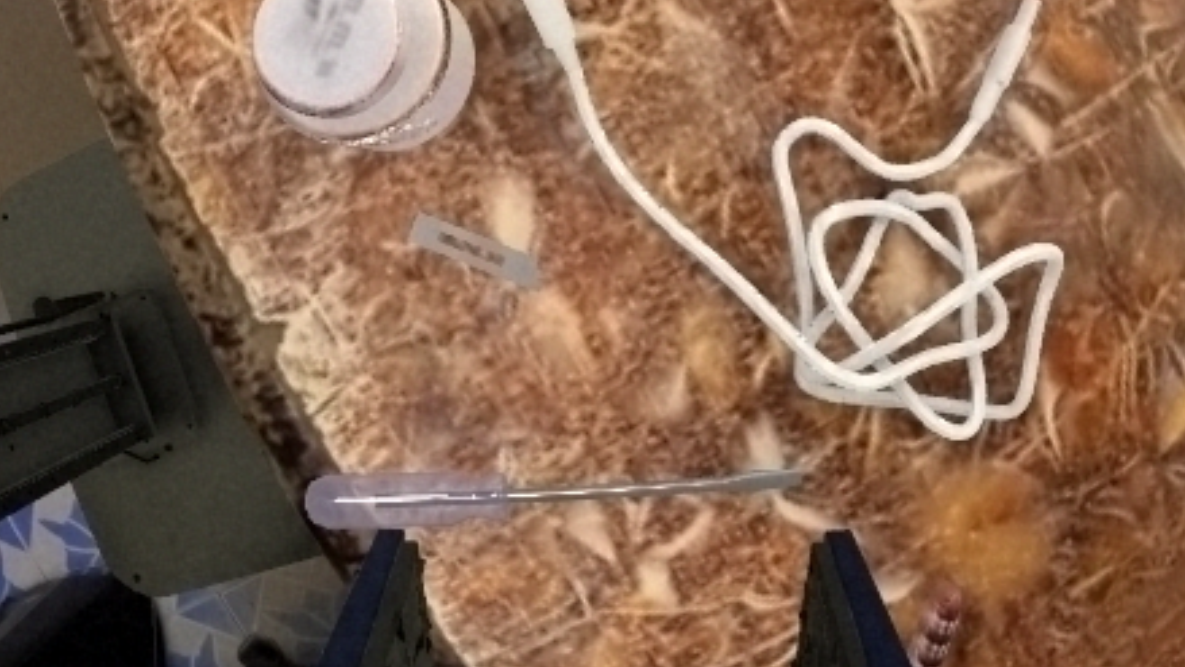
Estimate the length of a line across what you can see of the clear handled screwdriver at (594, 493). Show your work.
Physical size ≈ 14.2 cm
Edges: (305, 503), (782, 487)
Size in pixels = √((782 - 305)² + (503 - 487)²) = 477 px
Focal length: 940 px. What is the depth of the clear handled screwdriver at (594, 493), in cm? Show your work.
Distance from the camera = focal length · physical size / size in pixels = 940 · 14.2 / 477 = 28.0 cm
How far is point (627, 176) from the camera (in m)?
0.268
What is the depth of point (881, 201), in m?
0.262
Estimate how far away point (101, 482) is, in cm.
97.0
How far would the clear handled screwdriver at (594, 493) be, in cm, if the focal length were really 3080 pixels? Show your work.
Distance from the camera = focal length · physical size / size in pixels = 3080 · 14.2 / 477 = 91.7 cm
